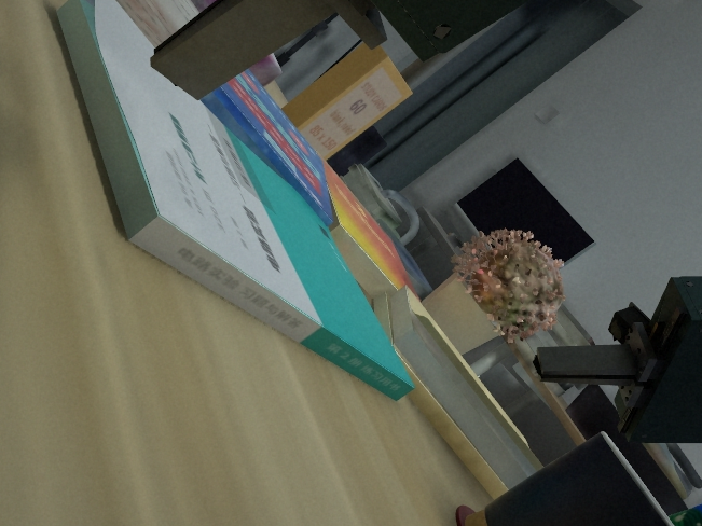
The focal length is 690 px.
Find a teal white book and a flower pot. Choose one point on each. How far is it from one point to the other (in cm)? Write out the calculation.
Teal white book: pixel (287, 254), depth ≈ 41.8 cm
Flower pot: pixel (490, 301), depth ≈ 70.9 cm
Difference across the image ≈ 19.2 cm
Depth difference = 70.9 − 41.8 = 29.1 cm
Distance = √(difference across the image² + depth difference²) = √(19.2² + 29.1²) = 34.9 cm
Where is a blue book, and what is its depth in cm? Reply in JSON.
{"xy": [266, 133], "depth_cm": 57.5}
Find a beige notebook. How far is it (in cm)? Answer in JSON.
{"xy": [459, 401], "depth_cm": 54.1}
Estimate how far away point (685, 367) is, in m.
0.504
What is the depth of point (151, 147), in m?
0.325
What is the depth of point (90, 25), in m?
0.373
